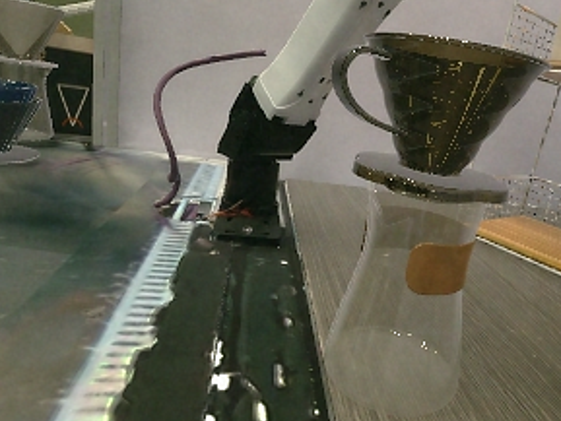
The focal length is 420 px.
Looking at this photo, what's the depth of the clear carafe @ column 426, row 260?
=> It's about 224 millimeters away.
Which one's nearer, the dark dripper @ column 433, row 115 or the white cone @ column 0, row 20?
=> The closer one is the dark dripper.
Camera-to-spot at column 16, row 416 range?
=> 232 millimeters from the camera.
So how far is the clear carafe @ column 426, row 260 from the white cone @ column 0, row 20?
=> Best guess: 743 millimeters.
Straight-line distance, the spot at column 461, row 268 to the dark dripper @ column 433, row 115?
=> The distance is about 90 millimeters.
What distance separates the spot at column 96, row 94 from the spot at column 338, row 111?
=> Around 425 millimeters, point to point.
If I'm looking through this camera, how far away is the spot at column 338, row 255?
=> The depth is 467 millimeters.
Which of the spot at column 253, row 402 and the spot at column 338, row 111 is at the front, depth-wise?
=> The spot at column 253, row 402 sits closer.
